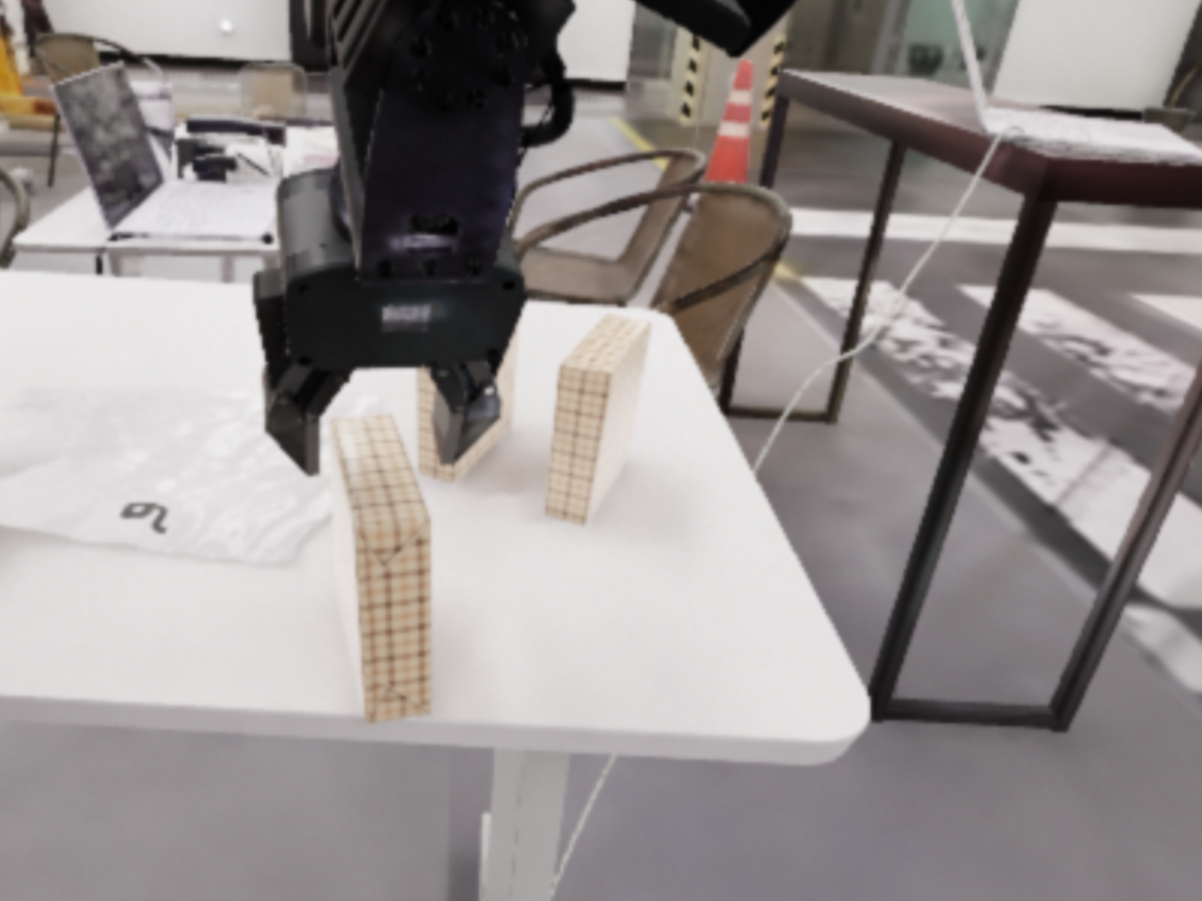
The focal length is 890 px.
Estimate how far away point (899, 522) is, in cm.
207.6
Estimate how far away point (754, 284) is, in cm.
173.2
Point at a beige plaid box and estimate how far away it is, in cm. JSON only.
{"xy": [381, 595], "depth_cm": 35.7}
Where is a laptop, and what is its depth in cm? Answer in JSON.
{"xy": [125, 179], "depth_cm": 153.3}
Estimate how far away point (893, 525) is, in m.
2.063
